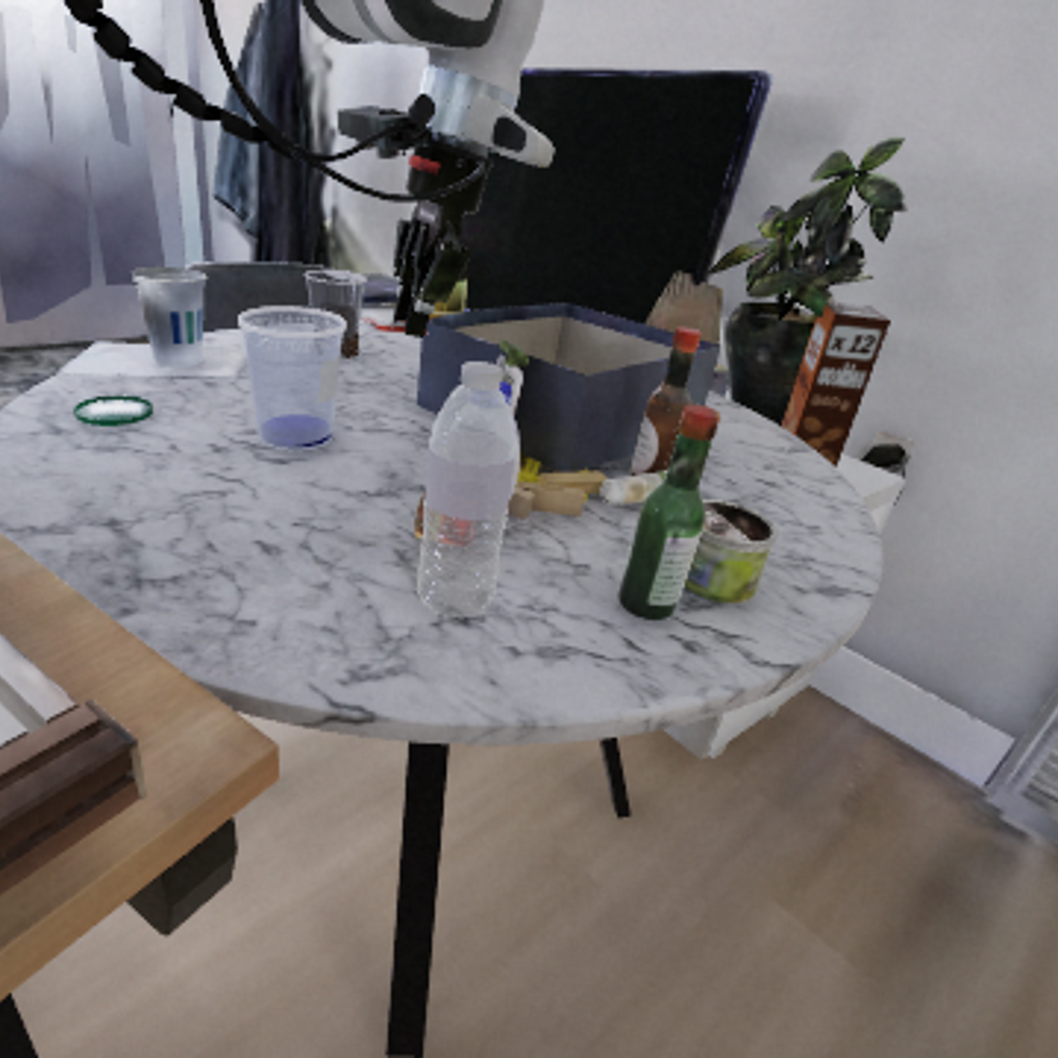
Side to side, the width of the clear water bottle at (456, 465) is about 6.0 cm.
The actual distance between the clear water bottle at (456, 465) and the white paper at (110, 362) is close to 72.9 cm.
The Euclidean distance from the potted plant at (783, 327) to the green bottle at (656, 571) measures 80.0 cm.
